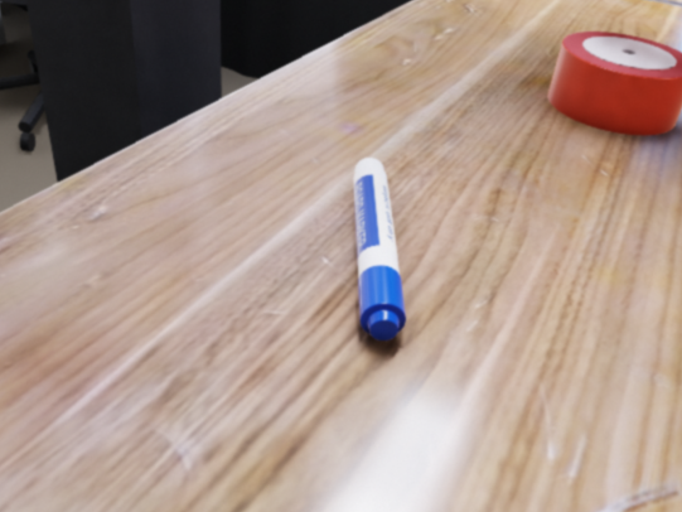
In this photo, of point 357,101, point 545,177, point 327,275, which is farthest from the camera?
point 357,101

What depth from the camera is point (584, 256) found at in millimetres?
315

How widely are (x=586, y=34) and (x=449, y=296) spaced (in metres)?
0.279

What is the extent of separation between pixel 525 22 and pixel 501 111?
0.706ft

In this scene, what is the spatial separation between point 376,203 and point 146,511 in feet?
0.531

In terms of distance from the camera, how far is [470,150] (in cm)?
39.3

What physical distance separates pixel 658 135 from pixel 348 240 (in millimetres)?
246

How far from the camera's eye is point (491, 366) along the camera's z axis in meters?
0.252

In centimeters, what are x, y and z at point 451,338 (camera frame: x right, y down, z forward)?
(4.3, 3.2, 26.2)

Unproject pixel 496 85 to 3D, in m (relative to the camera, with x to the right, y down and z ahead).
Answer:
(0.110, -0.121, 0.480)

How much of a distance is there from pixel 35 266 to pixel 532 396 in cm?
19.8

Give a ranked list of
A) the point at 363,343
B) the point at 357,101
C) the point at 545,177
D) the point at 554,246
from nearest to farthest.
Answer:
the point at 363,343 < the point at 554,246 < the point at 545,177 < the point at 357,101

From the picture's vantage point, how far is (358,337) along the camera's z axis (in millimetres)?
258

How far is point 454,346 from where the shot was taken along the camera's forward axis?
25.9 cm

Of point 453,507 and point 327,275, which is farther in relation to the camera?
point 327,275

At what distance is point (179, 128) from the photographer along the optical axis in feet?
1.260

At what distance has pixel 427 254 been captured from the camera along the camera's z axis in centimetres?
30.6

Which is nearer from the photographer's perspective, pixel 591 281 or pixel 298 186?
pixel 591 281

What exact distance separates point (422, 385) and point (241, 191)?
0.475 feet

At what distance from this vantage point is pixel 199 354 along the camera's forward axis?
24.4 cm

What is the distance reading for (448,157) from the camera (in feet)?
1.261

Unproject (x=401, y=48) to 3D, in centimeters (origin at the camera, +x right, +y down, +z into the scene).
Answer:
(4.7, -16.1, 52.5)
